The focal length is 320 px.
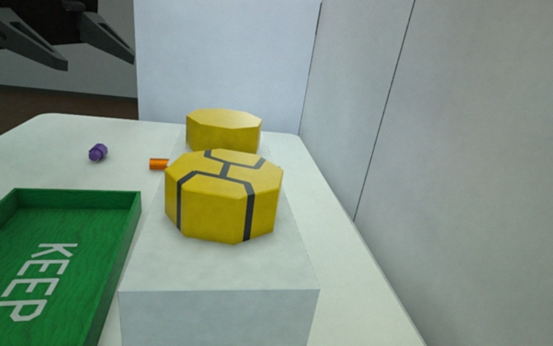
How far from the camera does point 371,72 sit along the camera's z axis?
1.510 ft

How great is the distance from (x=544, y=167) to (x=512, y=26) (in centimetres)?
10.9

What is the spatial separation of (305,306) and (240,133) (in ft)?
0.309

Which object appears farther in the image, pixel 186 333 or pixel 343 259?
pixel 343 259

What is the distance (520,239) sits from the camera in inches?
8.79

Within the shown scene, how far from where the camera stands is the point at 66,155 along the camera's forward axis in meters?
0.558

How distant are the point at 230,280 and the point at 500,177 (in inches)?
9.39

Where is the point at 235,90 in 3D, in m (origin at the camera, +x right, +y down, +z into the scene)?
(-0.099, -0.201, 0.785)

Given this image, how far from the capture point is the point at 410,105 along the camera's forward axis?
1.189 ft

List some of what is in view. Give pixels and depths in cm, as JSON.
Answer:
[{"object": "patterned yellow cap", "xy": [214, 183], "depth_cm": 10.0}]

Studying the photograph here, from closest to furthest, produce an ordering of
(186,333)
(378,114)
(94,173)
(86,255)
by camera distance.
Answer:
(186,333) < (86,255) < (378,114) < (94,173)

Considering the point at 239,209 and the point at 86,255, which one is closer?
the point at 239,209

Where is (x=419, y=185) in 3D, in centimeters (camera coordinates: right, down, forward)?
(14.9, 1.3, 33.8)

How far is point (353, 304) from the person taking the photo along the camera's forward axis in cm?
34.0

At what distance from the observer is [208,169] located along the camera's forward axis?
0.109 m

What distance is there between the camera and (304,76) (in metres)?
0.783

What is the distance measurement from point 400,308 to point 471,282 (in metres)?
0.103

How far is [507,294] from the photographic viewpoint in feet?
0.754
